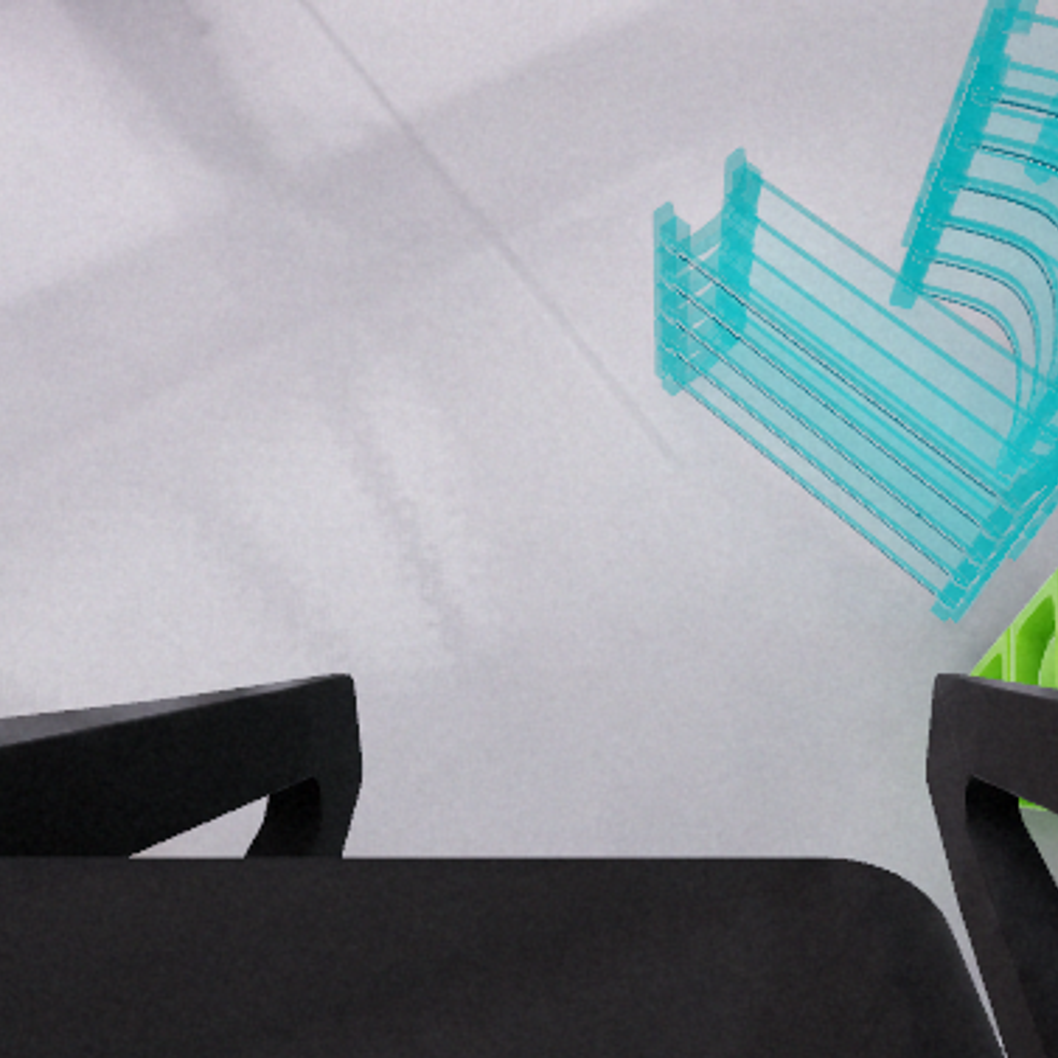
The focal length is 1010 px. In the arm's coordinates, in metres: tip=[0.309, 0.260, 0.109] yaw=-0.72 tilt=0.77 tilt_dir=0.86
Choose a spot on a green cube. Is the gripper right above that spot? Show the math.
Green cube: at (1031, 641)
Spot straight below the gripper: (656, 914)
Gap right in the image ≈ 0.108 m
Gap up in the image ≈ 0.068 m
Image right, in the arm's axes = (cos(yaw), sin(yaw)) = (cos(-0.72), sin(-0.72)) = (0.752, -0.659)
Image up, in the arm's axes = (-sin(yaw), cos(yaw)) = (0.659, 0.752)
Move = gap right * image right + gap up * image up = 0.108 * (0.752, -0.659) + 0.068 * (0.659, 0.752) = (0.126, -0.020) m
New position = tip + move = (0.309, 0.260) + (0.126, -0.020) = (0.435, 0.240) m
Length of the move = sqrt(0.126^2 + (-0.020)^2) = 0.128 m
Lined up (within 0.02 m)? 0.128 >= 0.02, so no
